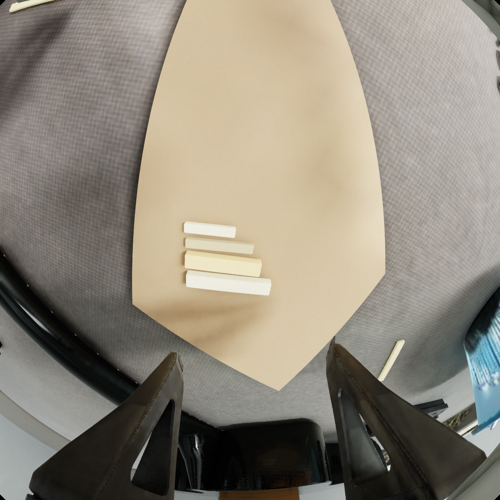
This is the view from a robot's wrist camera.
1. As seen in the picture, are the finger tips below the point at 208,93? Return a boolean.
True.
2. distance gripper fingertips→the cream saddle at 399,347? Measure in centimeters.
approx 17.6cm
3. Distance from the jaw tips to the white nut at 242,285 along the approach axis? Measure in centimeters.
3.9cm in the pointing direction.
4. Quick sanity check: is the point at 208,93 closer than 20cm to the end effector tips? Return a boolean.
true
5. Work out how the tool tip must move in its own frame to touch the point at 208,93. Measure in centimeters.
Using the gripper's own axes, the move from the fingertips to the point at 208,93 is 1.9cm left, 10.3cm up and 4.3cm forward.
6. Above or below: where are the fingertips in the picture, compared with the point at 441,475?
In the picture, the fingertips are above the point at 441,475.
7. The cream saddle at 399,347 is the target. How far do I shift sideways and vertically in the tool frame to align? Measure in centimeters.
It's 14.2cm right and 8.5cm down in the gripper's frame.
